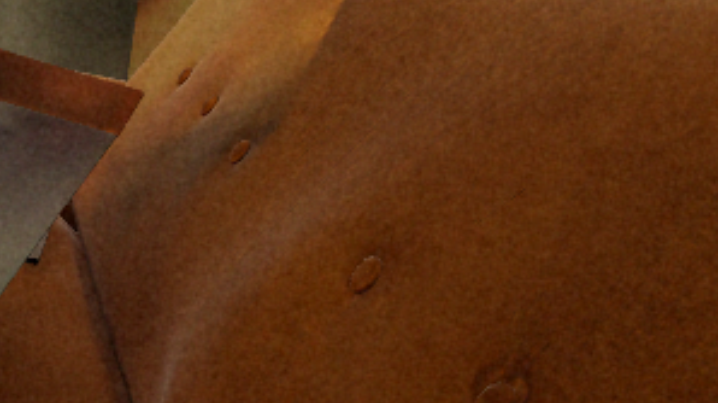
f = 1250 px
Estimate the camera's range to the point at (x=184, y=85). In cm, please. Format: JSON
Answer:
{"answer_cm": 129.6}
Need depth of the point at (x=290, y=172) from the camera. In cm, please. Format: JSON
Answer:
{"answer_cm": 89.0}
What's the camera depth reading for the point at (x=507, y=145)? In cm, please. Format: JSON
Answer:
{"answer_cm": 67.0}
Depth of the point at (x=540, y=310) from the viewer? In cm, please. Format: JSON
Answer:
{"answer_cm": 53.2}
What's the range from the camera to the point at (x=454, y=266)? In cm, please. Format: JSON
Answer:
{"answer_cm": 61.6}
